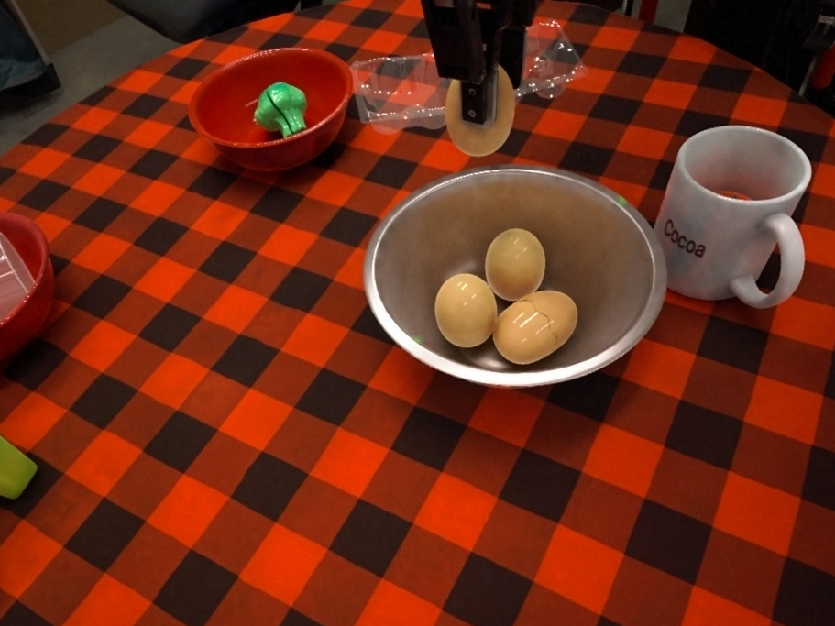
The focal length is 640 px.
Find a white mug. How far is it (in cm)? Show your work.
Location: (702, 242)
Endpoints: (720, 299), (747, 126)
Apparent size = sqrt((747 - 720)^2 + (299 - 126)^2) = 175 px
Real size: about 12.3 cm
Depth = focal length * real size / apparent size = 640 * 12.3 / 175 = 45.0 cm
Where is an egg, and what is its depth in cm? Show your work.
Location: (562, 310)
Endpoints: (538, 291), (570, 335)
Apparent size = sqrt((570 - 538)^2 + (335 - 291)^2) = 54 px
Real size: about 3.9 cm
Depth = focal length * real size / apparent size = 640 * 3.9 / 54 = 46.2 cm
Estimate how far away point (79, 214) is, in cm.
64.5
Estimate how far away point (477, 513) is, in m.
0.416
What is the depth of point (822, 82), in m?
0.706
